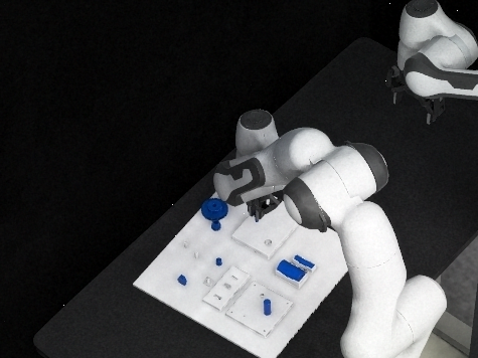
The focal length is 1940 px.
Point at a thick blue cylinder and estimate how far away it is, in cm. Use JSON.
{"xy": [287, 271], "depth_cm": 439.7}
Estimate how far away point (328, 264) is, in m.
4.44
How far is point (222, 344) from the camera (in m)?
4.32
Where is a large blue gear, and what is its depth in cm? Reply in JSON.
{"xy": [214, 213], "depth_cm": 451.9}
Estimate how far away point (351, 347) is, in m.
3.87
